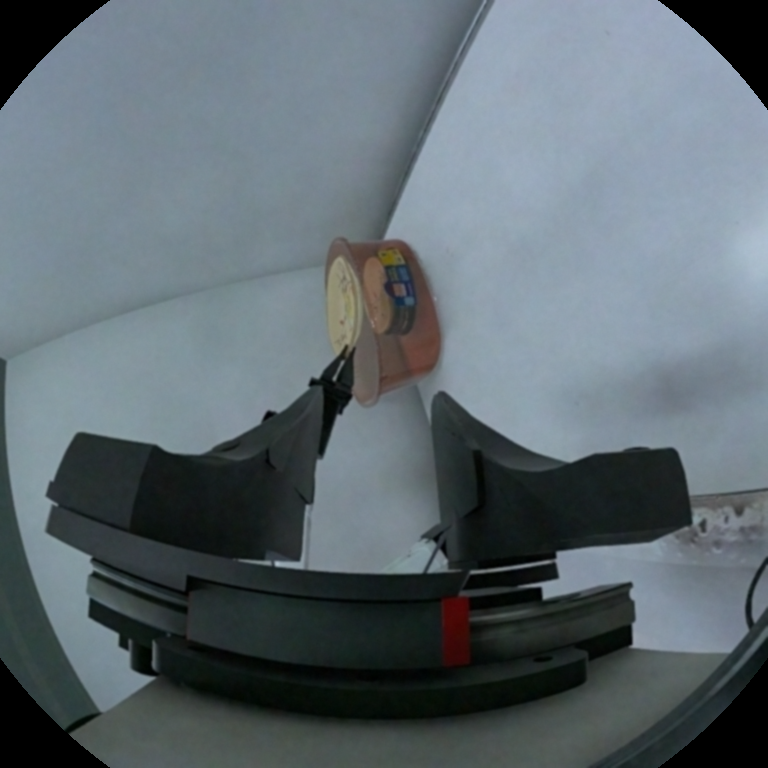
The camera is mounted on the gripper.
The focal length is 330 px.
| point x=561, y=71 left or right of hand | Right. |
| hand lateral shift for point x=606, y=223 | Right 9.7 in. |
| camera-to-point x=561, y=71 distance | 8.5 in. |
